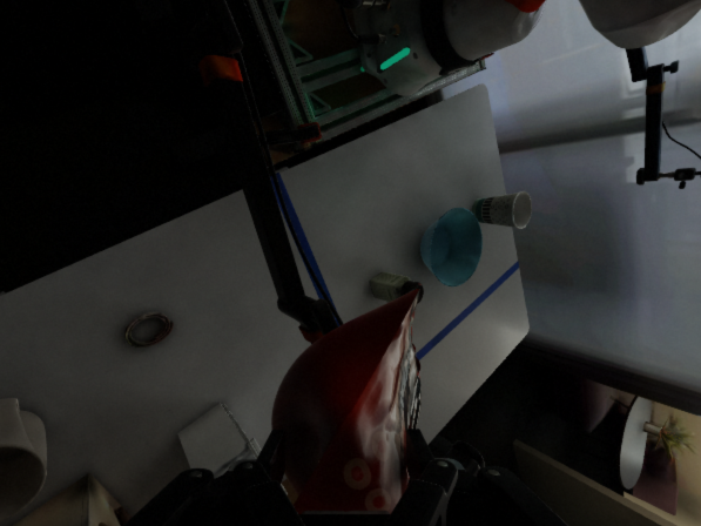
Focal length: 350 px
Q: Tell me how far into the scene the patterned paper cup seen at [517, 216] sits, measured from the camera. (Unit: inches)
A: Around 34 in
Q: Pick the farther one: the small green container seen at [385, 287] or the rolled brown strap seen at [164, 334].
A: The small green container
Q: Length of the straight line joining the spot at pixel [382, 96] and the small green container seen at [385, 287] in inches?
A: Around 14 in
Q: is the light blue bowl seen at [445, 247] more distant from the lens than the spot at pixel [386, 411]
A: Yes
